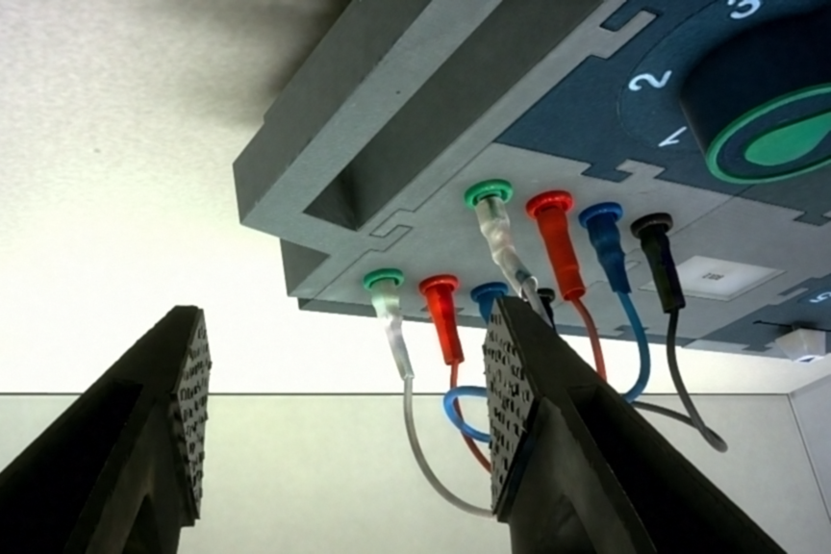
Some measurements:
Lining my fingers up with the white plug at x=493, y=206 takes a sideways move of 4.3 centimetres right.
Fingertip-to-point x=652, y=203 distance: 20.0 centimetres.
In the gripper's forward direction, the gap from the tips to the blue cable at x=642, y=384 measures 8.7 centimetres.
